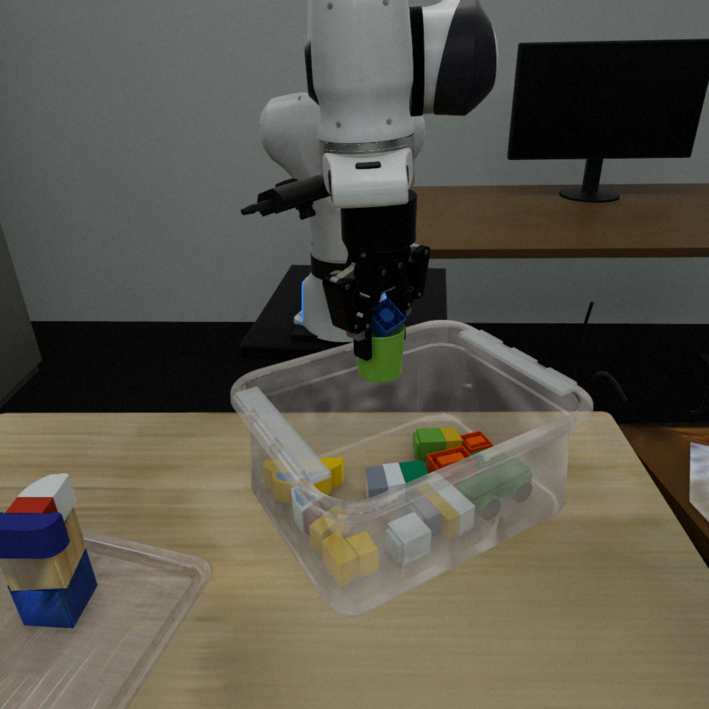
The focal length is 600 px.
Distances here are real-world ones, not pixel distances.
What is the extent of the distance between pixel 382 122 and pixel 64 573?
477mm

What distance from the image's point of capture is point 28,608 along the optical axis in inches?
21.40

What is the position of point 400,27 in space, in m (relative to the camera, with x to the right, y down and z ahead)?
(0.037, -0.263, 0.481)

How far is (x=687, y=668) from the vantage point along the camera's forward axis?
1.677 ft

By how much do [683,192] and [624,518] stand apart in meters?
1.838

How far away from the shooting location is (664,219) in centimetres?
180.8

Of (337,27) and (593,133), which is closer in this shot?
(337,27)

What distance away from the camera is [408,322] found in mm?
1108

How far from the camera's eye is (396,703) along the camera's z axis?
1.606ft

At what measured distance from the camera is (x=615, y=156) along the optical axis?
1.986m

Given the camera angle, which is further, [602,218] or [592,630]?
[602,218]

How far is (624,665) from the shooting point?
1.688 feet

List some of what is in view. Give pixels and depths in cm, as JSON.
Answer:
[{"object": "bright green cylinder", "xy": [381, 370], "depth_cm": 64.9}, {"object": "clear plastic bin", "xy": [372, 539], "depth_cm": 52.4}]

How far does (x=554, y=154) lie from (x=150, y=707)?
1.966 m

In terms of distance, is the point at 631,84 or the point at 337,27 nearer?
the point at 337,27

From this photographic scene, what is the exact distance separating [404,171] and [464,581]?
1.305 feet

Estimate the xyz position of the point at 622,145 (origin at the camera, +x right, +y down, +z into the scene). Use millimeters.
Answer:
(884, -690, 1969)

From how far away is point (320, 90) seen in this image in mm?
508
